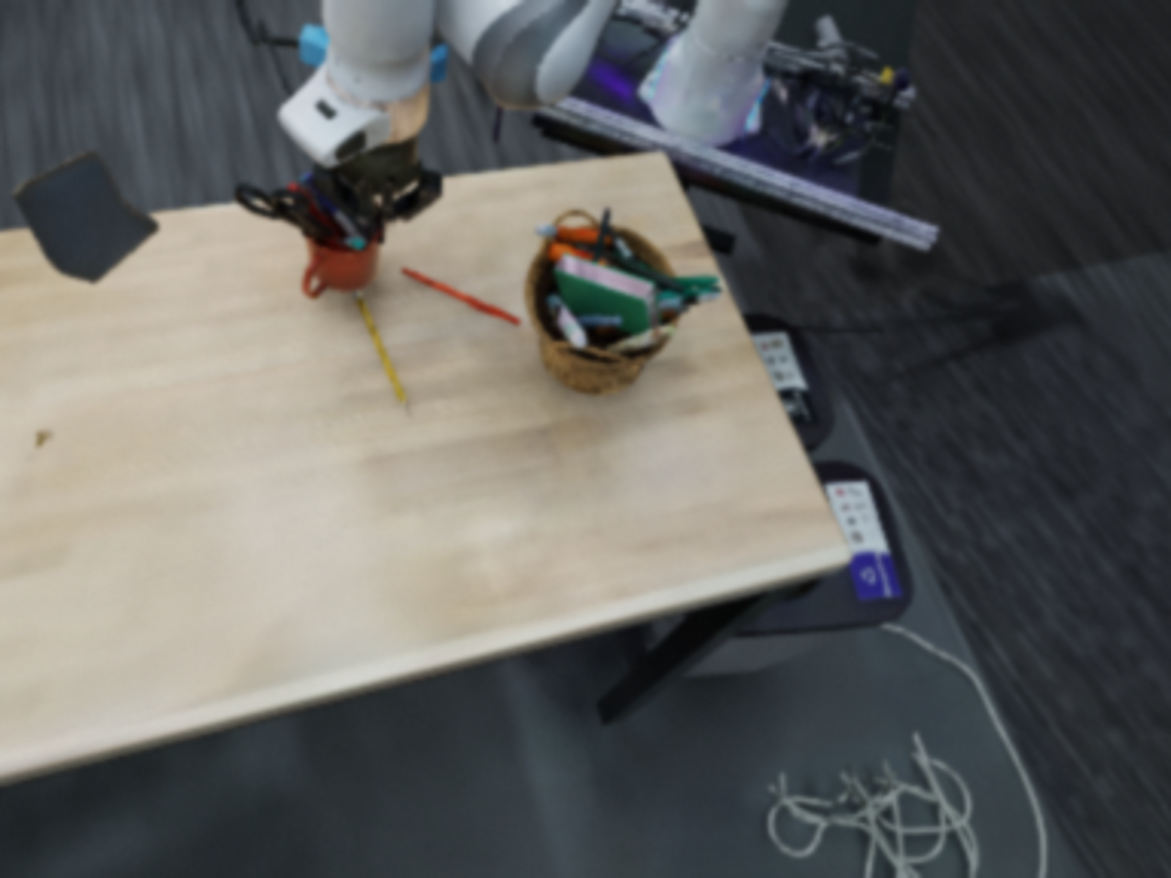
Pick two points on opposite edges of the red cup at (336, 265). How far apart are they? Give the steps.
Actual size ~ 8.1 cm
Endpoints: (308, 265), (381, 265)
Size in the image = 381 - 308 = 73 px
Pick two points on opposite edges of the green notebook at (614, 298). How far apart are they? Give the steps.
Actual size ~ 11.1 cm
Endpoints: (555, 279), (661, 314)
Size in the image = sqrt((661 - 555)**2 + (314 - 279)**2) = 112 px
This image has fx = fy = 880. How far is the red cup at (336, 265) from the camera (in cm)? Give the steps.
Distance = focal length * actual size / size in the image = 880 * 8.1 / 73 = 97.6 cm
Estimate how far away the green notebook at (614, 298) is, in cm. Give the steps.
Distance = focal length * actual size / size in the image = 880 * 11.1 / 112 = 87.2 cm
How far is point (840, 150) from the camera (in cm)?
133.3
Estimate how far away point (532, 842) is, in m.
1.686
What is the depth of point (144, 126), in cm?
238.7
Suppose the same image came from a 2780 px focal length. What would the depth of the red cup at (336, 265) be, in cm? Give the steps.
Distance = focal length * actual size / size in the image = 2780 * 8.1 / 73 = 308.5 cm
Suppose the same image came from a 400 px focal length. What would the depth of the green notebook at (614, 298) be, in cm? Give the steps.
Distance = focal length * actual size / size in the image = 400 * 11.1 / 112 = 39.6 cm
